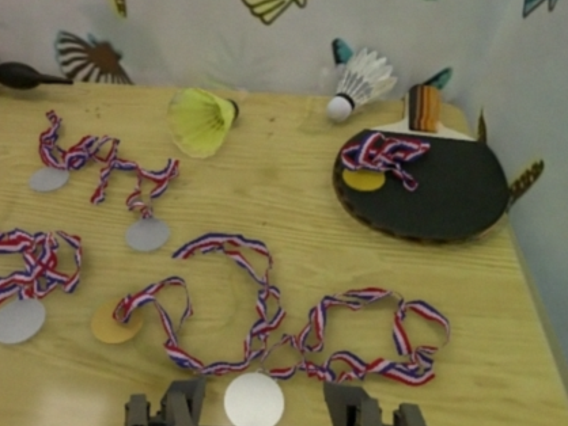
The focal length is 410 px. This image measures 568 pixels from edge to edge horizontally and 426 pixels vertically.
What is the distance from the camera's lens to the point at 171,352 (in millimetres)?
255

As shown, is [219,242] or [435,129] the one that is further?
[435,129]

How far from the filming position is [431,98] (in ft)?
1.627

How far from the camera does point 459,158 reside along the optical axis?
43.1 centimetres

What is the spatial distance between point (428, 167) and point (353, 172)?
0.243 ft

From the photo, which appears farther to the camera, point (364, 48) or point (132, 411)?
point (364, 48)

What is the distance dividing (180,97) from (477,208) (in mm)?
301

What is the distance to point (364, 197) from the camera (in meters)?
0.387

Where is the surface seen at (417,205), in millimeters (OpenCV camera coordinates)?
(118, -6, 383)

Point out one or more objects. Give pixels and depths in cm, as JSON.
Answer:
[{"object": "black table tennis paddle", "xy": [436, 210], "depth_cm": 37.9}, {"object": "silver medal", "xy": [46, 182], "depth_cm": 38.5}]

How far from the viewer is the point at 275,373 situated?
0.265 m

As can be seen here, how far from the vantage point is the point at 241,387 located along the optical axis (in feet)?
0.856

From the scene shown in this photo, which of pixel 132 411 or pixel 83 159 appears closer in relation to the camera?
pixel 132 411

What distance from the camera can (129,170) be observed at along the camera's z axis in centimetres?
41.0

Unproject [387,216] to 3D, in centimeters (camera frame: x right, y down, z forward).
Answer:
(9.0, 0.4, 37.2)

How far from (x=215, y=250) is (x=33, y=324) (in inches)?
5.98

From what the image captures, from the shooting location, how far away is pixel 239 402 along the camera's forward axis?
25.4 cm

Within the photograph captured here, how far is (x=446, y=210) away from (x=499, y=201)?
5.1 cm
